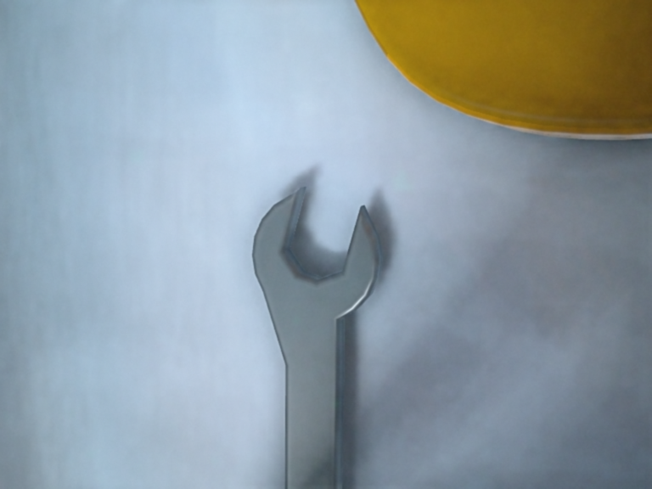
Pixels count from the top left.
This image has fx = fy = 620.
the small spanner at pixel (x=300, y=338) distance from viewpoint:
0.085 m
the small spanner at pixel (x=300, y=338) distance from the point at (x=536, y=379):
0.031 m
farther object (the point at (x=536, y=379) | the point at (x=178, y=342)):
The point at (x=178, y=342)
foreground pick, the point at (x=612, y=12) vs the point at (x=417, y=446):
The point at (x=612, y=12)
